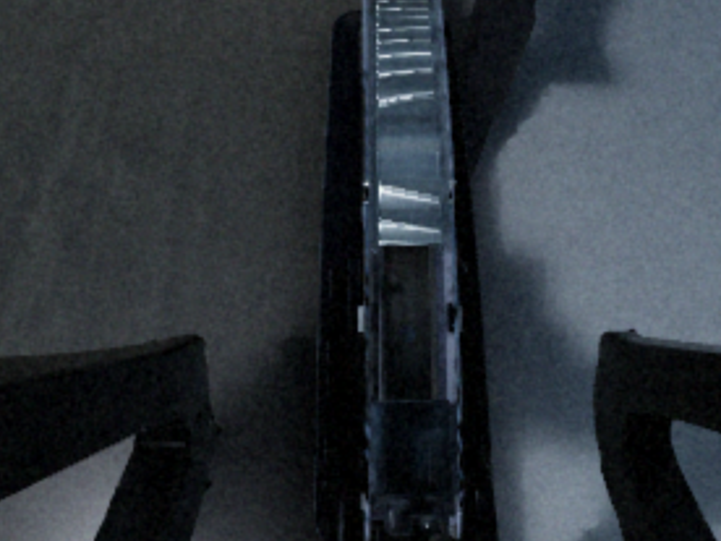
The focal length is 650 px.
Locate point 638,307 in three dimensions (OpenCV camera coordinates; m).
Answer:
(0.415, 0.060, 0.912)

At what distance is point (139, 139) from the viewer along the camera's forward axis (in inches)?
5.76

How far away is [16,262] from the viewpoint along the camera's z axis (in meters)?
0.136

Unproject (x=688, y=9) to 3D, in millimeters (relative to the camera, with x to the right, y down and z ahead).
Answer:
(652, -505, 1096)

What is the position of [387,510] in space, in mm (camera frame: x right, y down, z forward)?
(4, 37, 96)

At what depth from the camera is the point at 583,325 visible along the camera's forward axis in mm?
903

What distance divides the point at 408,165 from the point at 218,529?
0.261ft

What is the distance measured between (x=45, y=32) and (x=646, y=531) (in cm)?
17.8

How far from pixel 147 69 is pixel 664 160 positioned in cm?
101.5

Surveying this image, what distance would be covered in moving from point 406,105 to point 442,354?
0.149ft

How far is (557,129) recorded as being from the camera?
100.2 cm

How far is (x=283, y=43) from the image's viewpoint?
15.5 centimetres

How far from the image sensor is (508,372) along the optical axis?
882mm

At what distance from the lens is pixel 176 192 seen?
14.2 centimetres

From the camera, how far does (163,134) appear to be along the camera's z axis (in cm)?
14.7

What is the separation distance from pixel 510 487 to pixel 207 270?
79.2 cm

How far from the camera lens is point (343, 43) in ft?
0.473
